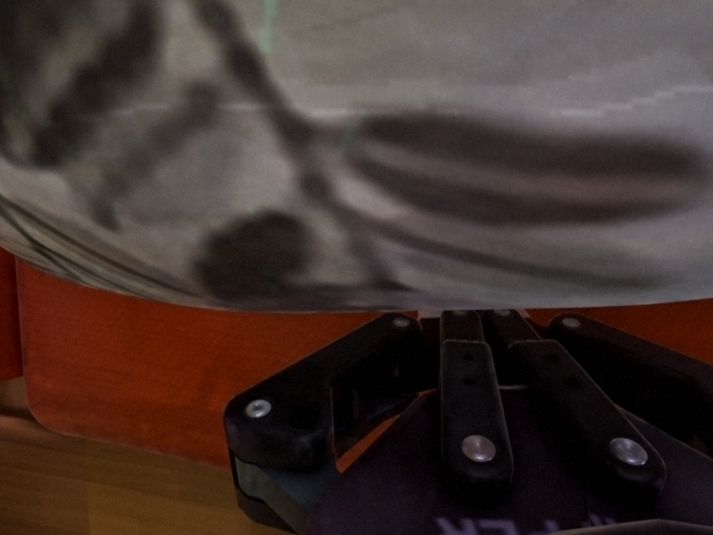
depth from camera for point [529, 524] 6.5 centimetres
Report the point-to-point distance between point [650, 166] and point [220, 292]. 8.2 centimetres
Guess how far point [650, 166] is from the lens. 4.8 centimetres
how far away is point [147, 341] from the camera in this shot 22.7 centimetres
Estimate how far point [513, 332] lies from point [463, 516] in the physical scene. 5.7 centimetres
